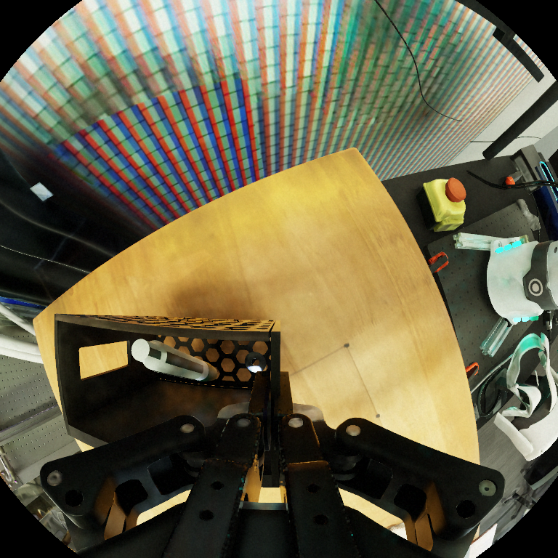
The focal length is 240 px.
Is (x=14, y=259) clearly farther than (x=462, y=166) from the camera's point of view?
No

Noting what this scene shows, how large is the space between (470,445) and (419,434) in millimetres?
133

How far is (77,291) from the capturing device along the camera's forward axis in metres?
0.251

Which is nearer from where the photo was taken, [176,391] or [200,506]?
[200,506]

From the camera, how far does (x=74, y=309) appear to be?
0.247 metres

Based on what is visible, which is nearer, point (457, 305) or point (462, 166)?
point (457, 305)

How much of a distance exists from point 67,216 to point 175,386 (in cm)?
35.6

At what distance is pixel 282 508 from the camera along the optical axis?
0.037m

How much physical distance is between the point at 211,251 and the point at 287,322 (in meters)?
0.116

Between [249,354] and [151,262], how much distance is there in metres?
0.163

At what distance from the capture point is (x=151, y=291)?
0.251m

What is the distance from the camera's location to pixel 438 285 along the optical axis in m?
0.371

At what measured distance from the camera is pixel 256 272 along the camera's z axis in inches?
10.03

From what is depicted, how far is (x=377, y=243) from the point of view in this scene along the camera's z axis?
260 millimetres

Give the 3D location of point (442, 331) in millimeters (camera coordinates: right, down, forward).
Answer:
(209, 67, 245)

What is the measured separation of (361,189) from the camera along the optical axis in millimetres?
270

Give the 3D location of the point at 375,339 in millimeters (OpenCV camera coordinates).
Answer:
(110, 69, 245)
